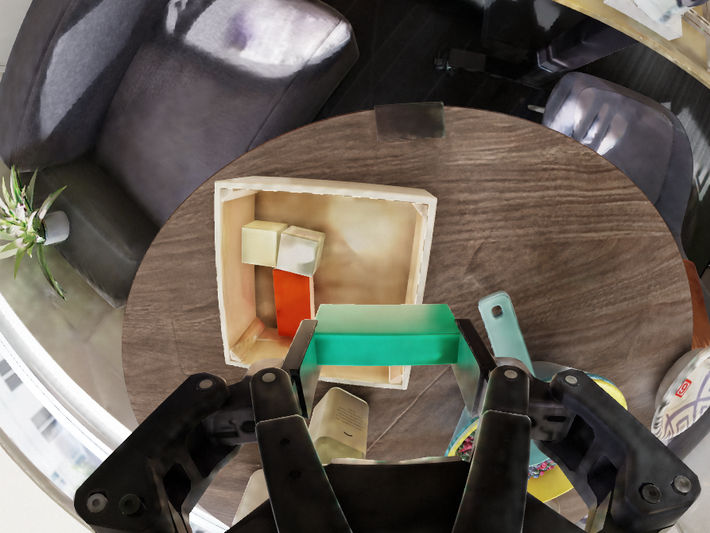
- At what distance from the camera does the plain block at (255,248) appear?
Options: 0.107m | 0.226m
- 0.226m
- how far the plain block at (255,248) from the light teal utensil at (510,334)
Options: 0.303m | 0.183m | 0.110m
- 0.183m
- Need the farther of the potted plant at (48,231) and the white patterned dish at (680,414) from the camera.
Options: the potted plant | the white patterned dish
- the potted plant
